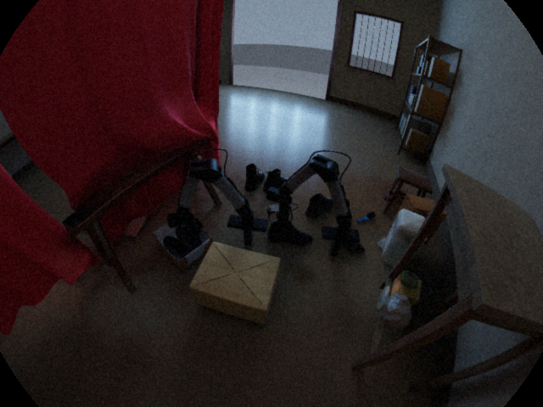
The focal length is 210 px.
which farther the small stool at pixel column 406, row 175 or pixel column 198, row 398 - The small stool at pixel column 406, row 175.
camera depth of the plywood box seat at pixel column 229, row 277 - 32.7 inches.
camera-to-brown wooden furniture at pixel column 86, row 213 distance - 26.7 inches.
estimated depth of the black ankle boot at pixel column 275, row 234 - 47.1 inches.
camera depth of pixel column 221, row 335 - 31.8 inches.
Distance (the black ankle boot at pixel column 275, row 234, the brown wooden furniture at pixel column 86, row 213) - 38.8 inches.
